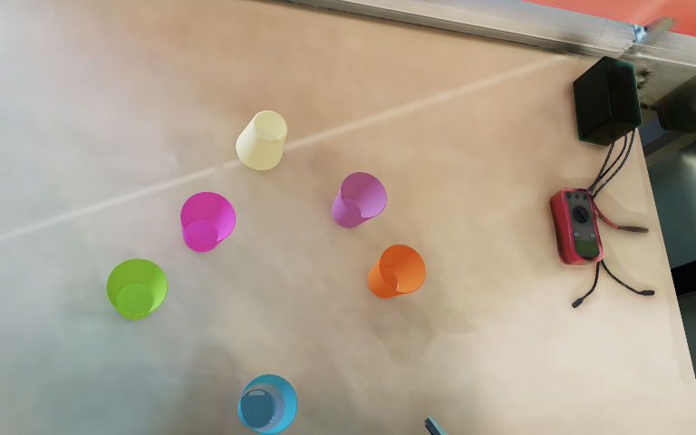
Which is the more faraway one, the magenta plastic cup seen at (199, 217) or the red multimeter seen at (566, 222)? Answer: From the camera's viewpoint, the farther of the magenta plastic cup seen at (199, 217) and the red multimeter seen at (566, 222) is the red multimeter.
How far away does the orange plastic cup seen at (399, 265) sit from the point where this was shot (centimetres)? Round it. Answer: The orange plastic cup seen at (399, 265) has a depth from the camera of 108 centimetres.
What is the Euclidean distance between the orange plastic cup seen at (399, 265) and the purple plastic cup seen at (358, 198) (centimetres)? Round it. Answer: The purple plastic cup seen at (358, 198) lies at a distance from the orange plastic cup seen at (399, 265) of about 13 centimetres.
